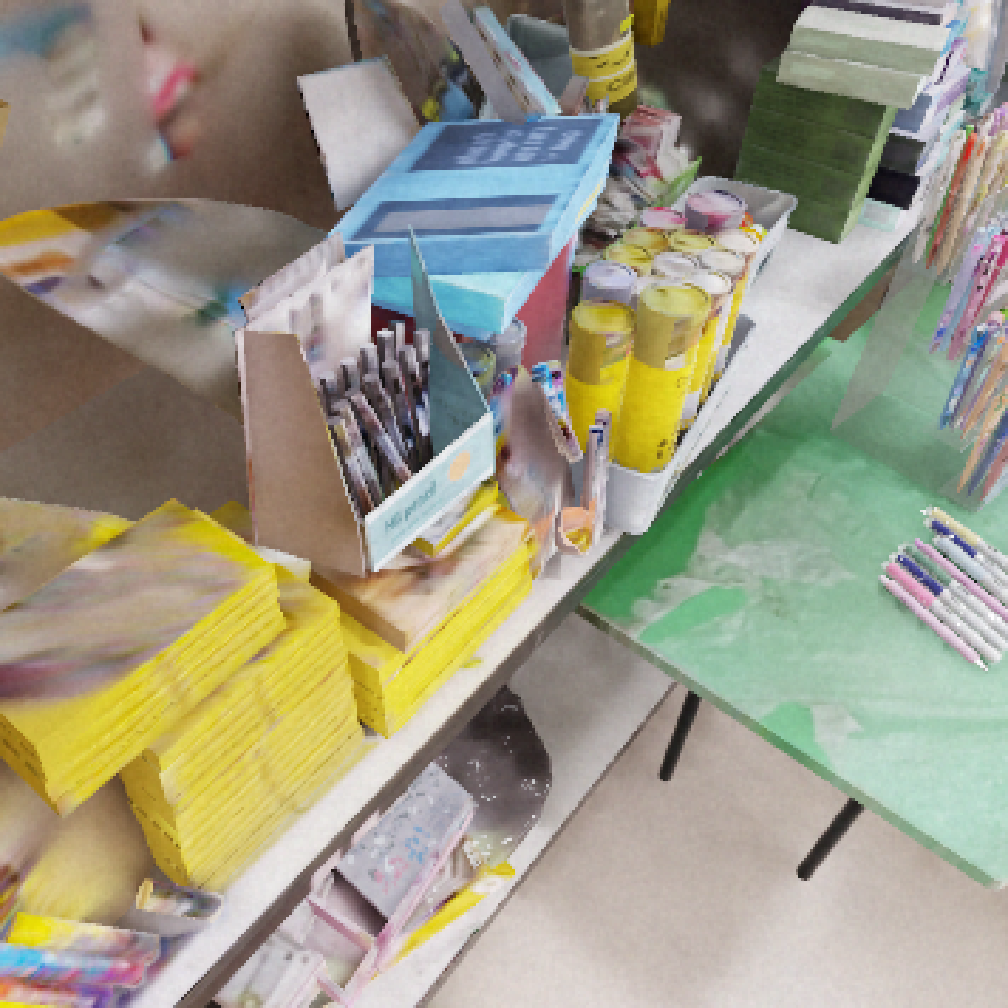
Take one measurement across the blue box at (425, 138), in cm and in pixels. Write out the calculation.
True size: about 23.9 cm
Edge pixels: (314, 144), (617, 130)
Apparent size = sqrt((617 - 314)^2 + (144 - 130)^2) = 303 px
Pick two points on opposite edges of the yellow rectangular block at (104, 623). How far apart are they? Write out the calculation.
True size: about 10.1 cm
Edge pixels: (60, 572), (183, 715)
Apparent size = sqrt((183 - 60)^2 + (715 - 572)^2) = 189 px
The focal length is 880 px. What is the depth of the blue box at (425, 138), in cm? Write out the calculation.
Distance = focal length * true size / apparent size = 880 * 23.9 / 303 = 69.4 cm
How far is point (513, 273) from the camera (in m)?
0.61
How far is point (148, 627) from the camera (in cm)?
44.2
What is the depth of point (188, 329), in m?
0.59
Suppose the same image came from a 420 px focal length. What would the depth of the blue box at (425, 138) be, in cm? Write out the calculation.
Distance = focal length * true size / apparent size = 420 * 23.9 / 303 = 33.1 cm
